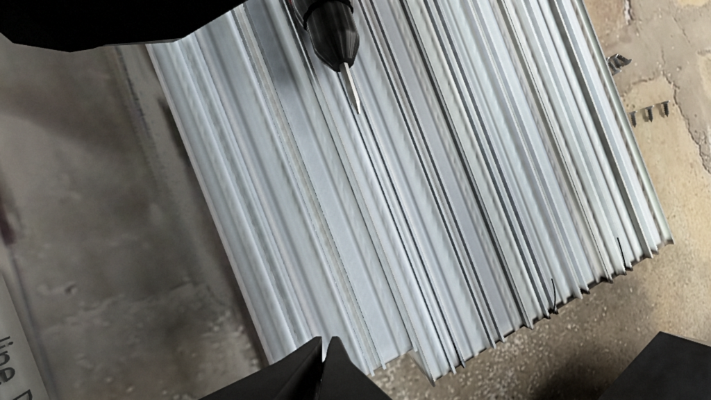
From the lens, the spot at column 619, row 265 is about 22.2cm away.
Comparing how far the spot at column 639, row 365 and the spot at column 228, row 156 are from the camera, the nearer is the spot at column 228, row 156.
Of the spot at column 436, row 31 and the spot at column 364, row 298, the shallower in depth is the spot at column 364, row 298.
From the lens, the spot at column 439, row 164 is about 19.3cm away.
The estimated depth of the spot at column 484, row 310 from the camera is 19.1cm.
